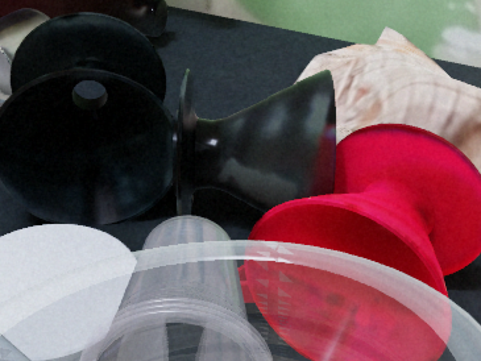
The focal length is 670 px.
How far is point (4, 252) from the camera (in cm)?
31.6
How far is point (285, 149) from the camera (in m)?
0.311
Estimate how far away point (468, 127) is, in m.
0.362
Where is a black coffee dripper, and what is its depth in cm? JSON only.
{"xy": [243, 144], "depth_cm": 32.2}
